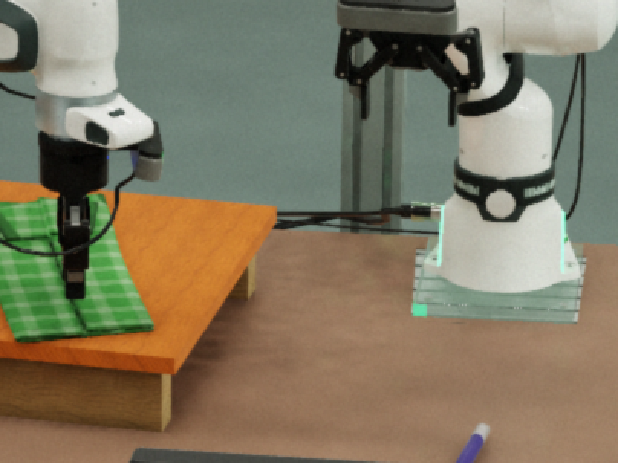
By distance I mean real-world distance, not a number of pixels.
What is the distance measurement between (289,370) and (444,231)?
0.995 feet

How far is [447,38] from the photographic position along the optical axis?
404.0 centimetres

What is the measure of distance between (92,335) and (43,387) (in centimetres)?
8.3

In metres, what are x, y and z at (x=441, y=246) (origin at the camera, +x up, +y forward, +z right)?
(-0.018, 4.716, 0.158)

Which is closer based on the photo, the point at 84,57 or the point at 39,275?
the point at 84,57

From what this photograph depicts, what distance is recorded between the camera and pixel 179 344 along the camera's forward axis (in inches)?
170.42

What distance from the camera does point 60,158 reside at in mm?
4235

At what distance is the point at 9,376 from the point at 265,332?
0.387 metres

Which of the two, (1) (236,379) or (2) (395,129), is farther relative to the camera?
(2) (395,129)

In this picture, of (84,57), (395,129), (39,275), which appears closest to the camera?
(84,57)

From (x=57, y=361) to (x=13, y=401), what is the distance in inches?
3.44

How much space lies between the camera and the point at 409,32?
13.266 ft

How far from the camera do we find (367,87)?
13.405 ft

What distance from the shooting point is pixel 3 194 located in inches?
187.28

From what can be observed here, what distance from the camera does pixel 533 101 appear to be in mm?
4625

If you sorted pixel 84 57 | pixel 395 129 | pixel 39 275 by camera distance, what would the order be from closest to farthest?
1. pixel 84 57
2. pixel 39 275
3. pixel 395 129

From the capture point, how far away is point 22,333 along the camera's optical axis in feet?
14.200

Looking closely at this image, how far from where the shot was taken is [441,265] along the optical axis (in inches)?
185.77

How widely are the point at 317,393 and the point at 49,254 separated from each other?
1.328 ft

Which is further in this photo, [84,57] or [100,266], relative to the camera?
[100,266]

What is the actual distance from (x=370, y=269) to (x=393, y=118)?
34.2cm

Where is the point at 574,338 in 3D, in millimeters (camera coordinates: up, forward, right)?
(-125, 4630, 311)

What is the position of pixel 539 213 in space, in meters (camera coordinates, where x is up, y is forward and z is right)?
(0.022, 4.668, 0.272)
